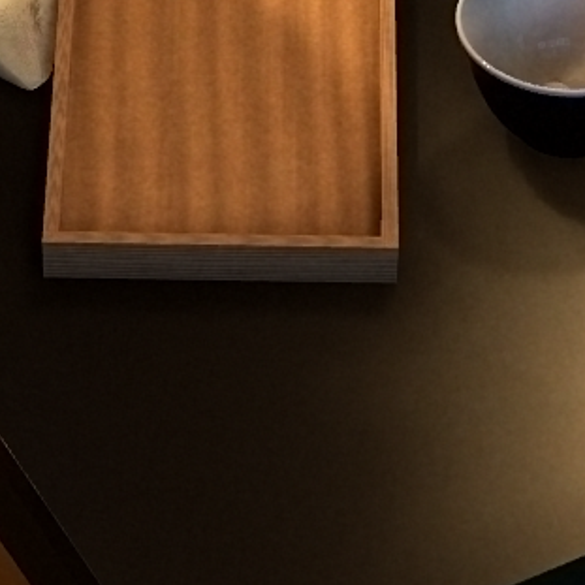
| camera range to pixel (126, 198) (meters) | 2.21 |
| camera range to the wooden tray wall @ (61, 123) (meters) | 2.22 |
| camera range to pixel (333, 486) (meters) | 2.08 |
